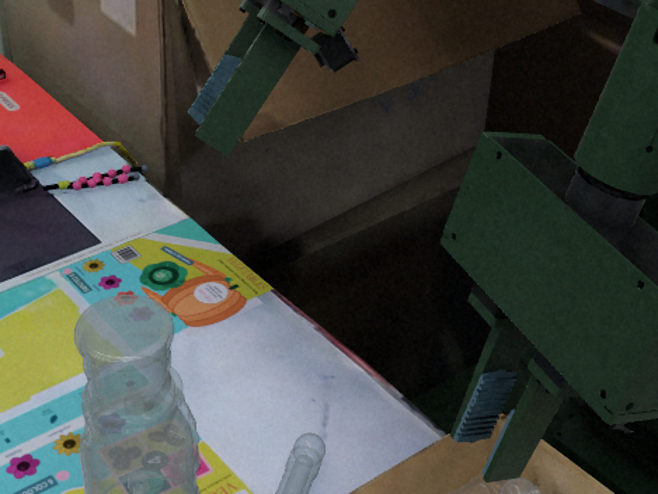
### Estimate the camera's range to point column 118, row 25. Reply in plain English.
It's roughly 1.18 m from the lens.

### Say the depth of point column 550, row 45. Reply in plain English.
The camera is 1.98 m from point column 550, row 45.

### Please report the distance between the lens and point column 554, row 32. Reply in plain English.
1.96 m, roughly.

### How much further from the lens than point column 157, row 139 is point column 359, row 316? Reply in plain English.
It's 0.27 m farther away.

